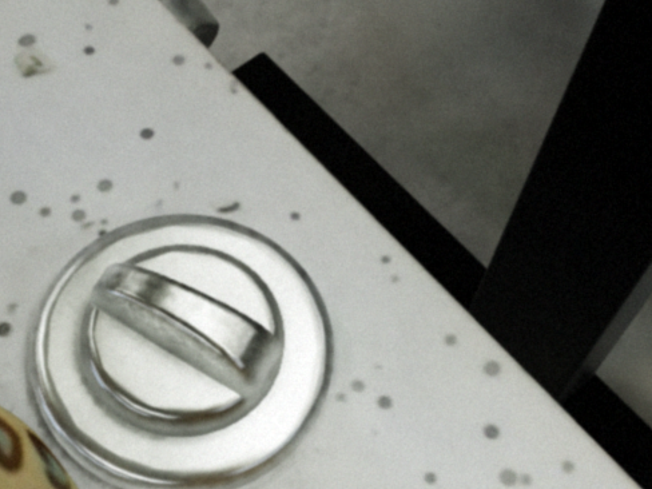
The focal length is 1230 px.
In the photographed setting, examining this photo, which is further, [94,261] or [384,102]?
[384,102]

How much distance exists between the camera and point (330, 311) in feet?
0.749

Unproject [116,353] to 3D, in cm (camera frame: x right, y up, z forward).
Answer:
(-3.5, -1.8, 20.8)

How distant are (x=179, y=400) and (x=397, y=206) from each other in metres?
0.664

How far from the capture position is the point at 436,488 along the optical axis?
0.701 feet

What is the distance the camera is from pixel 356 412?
8.63 inches

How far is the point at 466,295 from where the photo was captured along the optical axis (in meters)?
0.834

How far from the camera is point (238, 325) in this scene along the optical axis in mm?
204

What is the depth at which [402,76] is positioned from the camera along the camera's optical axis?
0.964 meters

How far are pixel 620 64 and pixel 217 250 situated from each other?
0.350 metres

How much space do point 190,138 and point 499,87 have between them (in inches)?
29.47

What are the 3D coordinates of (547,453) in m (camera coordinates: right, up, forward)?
(0.039, -0.037, 0.219)

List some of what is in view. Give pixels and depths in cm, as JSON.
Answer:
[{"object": "stove knob", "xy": [193, 349], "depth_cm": 20.4}]

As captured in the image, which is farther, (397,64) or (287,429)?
(397,64)

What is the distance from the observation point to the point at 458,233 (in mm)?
901

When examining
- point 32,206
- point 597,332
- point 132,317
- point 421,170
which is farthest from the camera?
point 421,170

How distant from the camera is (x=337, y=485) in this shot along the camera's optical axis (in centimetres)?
21.2

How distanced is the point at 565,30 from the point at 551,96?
6.9cm
